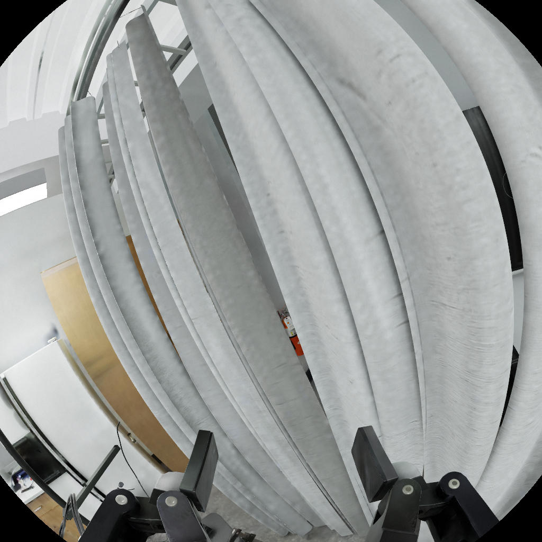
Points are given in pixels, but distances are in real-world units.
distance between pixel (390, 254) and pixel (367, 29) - 232 millimeters.
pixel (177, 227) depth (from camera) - 446 millimeters.
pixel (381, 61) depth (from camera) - 125 millimeters.
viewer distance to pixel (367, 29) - 112 millimeters.
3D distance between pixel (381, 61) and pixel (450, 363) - 323 millimeters.
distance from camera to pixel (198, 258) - 418 millimeters.
